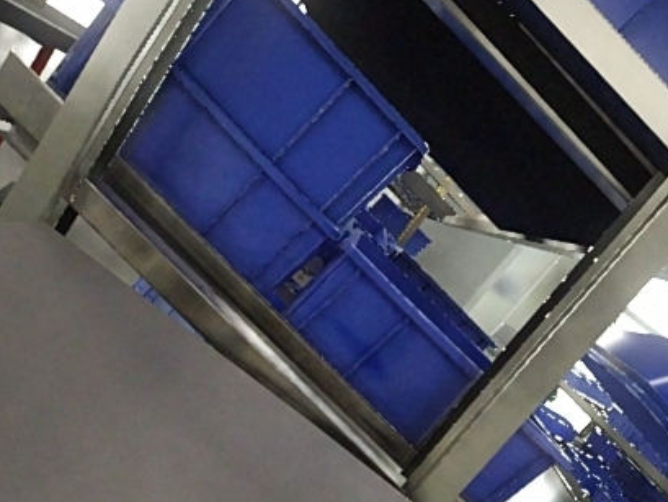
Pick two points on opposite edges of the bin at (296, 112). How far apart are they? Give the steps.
True size ≈ 16.8 cm
Edge pixels: (248, 135), (339, 50)
Size in the image = √((339 - 248)² + (135 - 50)²) = 125 px
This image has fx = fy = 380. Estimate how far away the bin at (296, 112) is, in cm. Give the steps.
Depth = focal length · true size / size in the image = 380 · 16.8 / 125 = 51.1 cm
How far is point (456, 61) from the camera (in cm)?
58.9
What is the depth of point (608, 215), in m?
0.58
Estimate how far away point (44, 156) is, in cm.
46.0
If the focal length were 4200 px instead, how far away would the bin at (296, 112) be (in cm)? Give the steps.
Depth = focal length · true size / size in the image = 4200 · 16.8 / 125 = 564.5 cm
